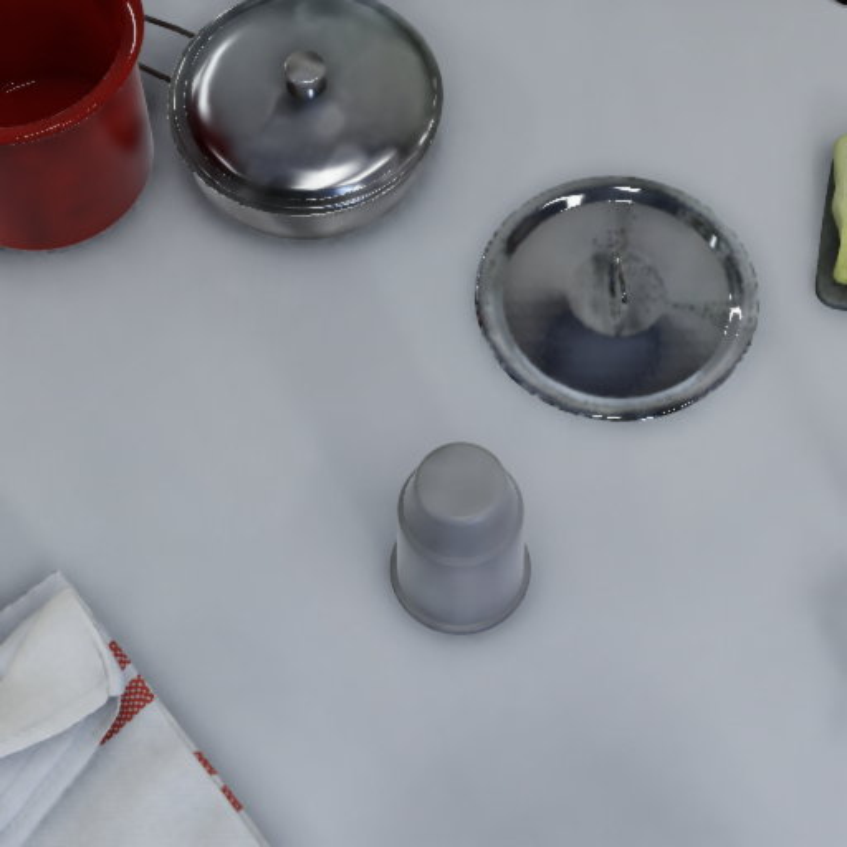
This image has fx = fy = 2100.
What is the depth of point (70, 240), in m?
0.747
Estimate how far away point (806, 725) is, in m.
0.672
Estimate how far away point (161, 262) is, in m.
0.752
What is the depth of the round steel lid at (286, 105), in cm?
74.9
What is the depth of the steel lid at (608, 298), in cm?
73.9
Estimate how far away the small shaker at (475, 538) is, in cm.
66.1
